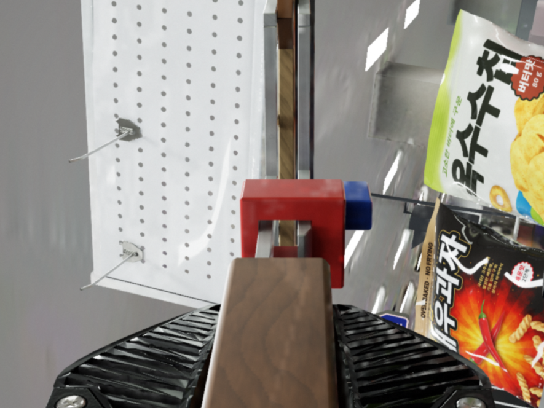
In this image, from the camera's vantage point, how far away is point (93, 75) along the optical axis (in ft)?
2.817

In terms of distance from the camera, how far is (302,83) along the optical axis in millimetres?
270

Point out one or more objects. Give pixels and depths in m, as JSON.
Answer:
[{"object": "snack rack", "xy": [102, 209], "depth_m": 0.921}]

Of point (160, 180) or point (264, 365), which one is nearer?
point (264, 365)

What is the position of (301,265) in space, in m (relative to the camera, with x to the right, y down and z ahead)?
(0.007, 0.014, 0.200)

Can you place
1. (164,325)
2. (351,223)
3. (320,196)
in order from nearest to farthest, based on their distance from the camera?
(164,325)
(320,196)
(351,223)

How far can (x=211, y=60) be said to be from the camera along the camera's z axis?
81.0 cm

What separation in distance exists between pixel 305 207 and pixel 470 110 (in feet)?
1.719

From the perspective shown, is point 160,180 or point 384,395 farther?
point 160,180

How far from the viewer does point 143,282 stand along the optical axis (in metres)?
0.942

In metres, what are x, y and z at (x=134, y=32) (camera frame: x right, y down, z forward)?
(-0.129, -0.162, 0.825)

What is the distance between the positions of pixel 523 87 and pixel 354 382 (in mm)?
569

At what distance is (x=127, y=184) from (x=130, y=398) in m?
0.755

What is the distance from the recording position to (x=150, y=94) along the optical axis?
845 mm

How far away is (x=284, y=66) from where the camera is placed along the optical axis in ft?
0.946

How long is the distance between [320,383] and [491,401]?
0.030 m

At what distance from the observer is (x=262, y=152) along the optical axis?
82.2cm

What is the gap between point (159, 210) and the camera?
897mm
